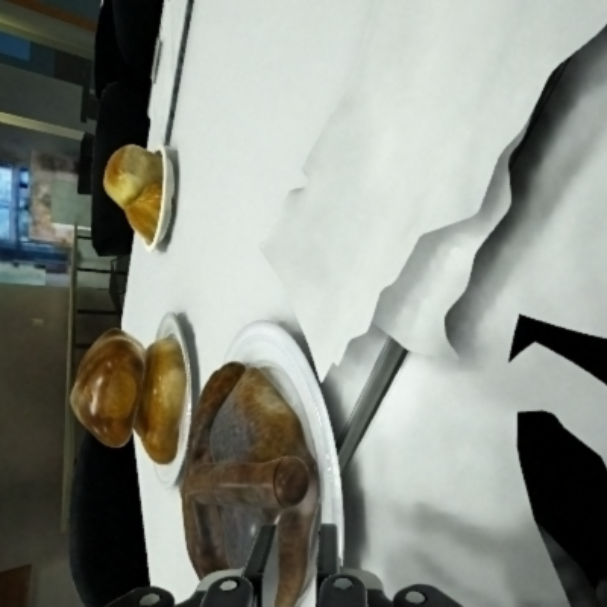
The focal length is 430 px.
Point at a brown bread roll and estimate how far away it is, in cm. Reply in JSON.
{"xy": [116, 351], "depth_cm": 41.9}
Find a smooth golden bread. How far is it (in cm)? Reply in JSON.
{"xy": [134, 179], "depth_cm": 53.7}
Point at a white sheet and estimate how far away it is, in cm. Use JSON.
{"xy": [456, 125], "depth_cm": 13.9}
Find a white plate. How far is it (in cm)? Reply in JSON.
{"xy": [161, 474], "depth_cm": 47.2}
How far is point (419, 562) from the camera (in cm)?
15.9
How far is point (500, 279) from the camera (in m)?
0.14
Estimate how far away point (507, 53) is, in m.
0.12
